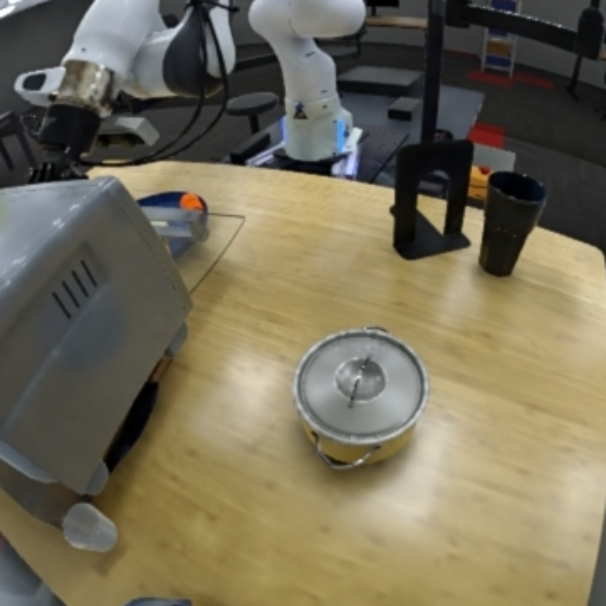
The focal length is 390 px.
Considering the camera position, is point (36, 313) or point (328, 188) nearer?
point (36, 313)

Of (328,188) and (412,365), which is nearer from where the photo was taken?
(412,365)

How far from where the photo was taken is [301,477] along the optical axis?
1.095ft

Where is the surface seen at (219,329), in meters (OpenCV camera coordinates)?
(-0.103, 0.032, 0.475)

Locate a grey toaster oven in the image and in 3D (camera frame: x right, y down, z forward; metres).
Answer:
(111, 272), at (-0.149, -0.027, 0.282)

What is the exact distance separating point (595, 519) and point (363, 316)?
342 millimetres

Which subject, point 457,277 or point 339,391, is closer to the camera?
point 339,391

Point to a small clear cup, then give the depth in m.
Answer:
(83,534), 0.293 m

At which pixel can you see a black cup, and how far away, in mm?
(504, 232), 436 mm

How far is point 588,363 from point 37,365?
543mm

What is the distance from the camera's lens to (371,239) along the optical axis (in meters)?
0.569

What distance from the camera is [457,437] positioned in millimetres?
342

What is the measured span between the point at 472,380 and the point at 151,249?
341 millimetres

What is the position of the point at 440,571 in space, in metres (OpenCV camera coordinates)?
(0.111, 0.220, 0.256)

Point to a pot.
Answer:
[376, 454]

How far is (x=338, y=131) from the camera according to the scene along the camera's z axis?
2.715ft

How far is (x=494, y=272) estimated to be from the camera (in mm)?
487

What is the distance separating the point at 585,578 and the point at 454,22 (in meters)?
0.697

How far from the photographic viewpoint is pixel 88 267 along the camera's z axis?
0.855 ft

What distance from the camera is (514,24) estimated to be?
377 millimetres

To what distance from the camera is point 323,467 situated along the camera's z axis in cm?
33.9

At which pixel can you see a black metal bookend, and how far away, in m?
[425,156], 0.463 m
